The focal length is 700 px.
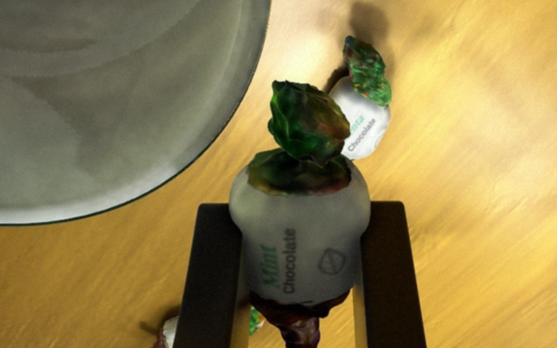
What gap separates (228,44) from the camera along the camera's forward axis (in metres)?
0.140

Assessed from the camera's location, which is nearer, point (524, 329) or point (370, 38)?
point (370, 38)

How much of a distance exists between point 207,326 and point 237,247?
1.4 centimetres

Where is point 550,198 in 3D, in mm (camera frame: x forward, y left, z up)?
(250, -99, -9)

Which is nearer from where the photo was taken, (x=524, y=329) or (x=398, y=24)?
(x=398, y=24)

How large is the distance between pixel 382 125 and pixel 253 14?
0.360ft

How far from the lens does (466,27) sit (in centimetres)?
21.1

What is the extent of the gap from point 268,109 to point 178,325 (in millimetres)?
153

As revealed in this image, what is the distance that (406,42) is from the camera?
0.216 meters

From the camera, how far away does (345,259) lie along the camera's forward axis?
0.100 meters

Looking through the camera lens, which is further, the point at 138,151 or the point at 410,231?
the point at 410,231

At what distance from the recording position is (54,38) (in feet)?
0.649

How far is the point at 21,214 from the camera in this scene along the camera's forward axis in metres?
0.150

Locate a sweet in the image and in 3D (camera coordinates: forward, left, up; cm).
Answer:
[305, 192], at (9.5, -0.4, -0.3)

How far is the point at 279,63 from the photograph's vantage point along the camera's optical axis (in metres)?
0.224

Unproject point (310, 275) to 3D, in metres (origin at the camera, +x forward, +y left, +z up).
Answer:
(0.101, -0.005, -0.015)

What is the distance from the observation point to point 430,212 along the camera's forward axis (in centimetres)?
25.9
